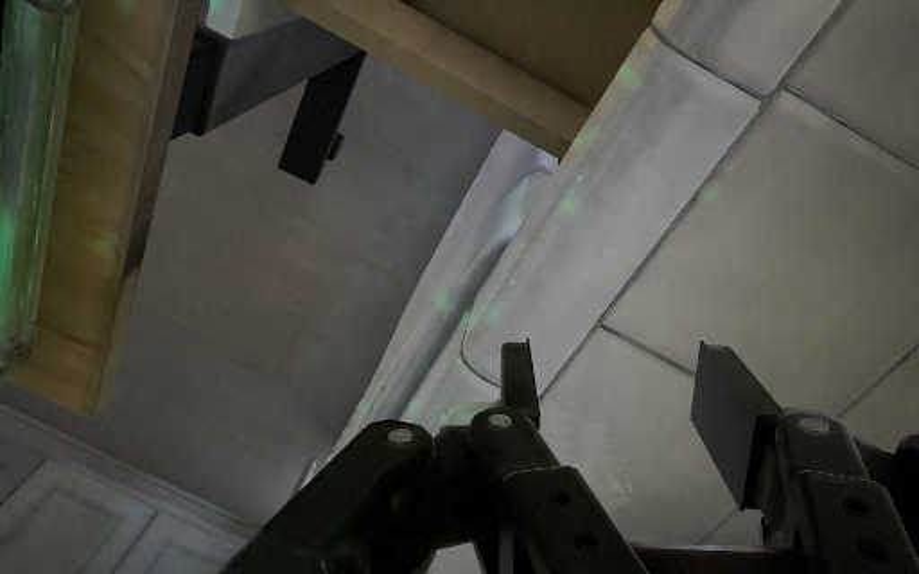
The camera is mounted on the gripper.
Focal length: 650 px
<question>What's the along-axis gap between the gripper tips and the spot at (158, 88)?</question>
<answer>Close to 27.9 cm.</answer>
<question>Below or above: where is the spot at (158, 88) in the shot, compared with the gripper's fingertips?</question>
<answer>The spot at (158, 88) appears above the gripper's fingertips in the shot.</answer>
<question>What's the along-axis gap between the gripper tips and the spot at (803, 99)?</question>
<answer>Close to 8.8 cm.</answer>
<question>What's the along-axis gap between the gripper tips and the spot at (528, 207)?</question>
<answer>Close to 22.7 cm.</answer>
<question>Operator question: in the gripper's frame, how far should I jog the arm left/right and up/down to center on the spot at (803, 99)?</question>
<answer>It's 7.4 cm right and 6.4 cm up.</answer>
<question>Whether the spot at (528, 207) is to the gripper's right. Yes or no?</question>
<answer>no</answer>
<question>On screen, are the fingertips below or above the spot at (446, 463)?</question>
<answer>In the picture, the fingertips are above the spot at (446, 463).</answer>
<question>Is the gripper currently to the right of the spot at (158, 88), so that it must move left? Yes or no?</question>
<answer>yes</answer>
